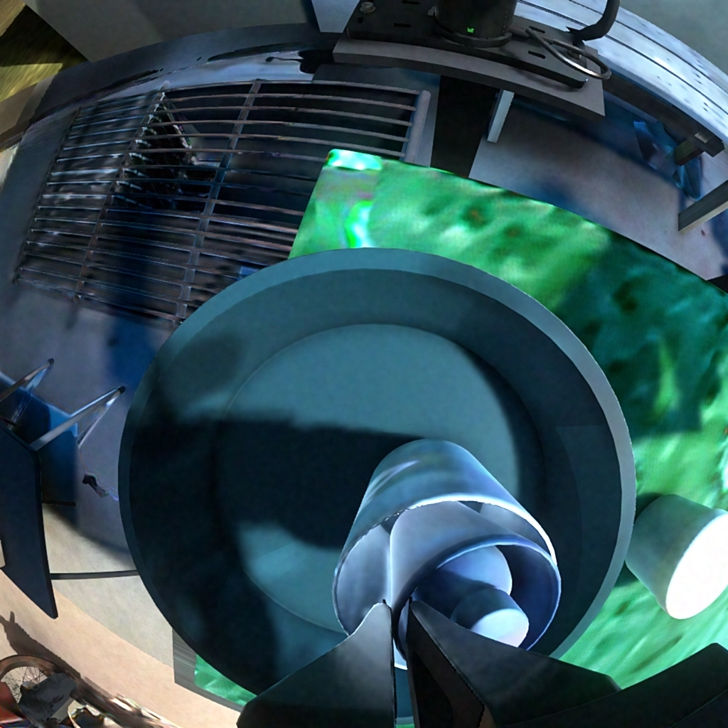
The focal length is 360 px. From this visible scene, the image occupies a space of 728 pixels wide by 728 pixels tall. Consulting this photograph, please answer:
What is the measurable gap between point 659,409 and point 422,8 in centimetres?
36.6

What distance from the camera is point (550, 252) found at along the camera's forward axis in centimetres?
20.3

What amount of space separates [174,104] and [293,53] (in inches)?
19.79

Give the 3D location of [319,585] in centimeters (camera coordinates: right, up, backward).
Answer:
(-3.0, -14.9, -21.3)

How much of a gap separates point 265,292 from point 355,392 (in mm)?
86

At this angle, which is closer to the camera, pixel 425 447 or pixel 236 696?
pixel 425 447

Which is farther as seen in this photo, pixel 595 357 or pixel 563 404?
pixel 595 357

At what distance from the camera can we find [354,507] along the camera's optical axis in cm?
21.1

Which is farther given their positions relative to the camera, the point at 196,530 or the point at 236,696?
the point at 236,696

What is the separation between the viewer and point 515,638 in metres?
0.076

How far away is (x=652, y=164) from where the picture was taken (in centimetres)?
72.2

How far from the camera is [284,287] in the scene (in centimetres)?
15.0

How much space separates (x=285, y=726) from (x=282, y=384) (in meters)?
0.196

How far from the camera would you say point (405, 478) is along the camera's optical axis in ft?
0.433

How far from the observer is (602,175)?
29.42 inches

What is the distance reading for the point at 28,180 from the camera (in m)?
0.976

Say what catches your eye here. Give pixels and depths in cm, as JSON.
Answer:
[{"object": "metal grate", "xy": [413, 143], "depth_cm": 77.5}]

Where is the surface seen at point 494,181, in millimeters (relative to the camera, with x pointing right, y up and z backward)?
(324, 452, -785)
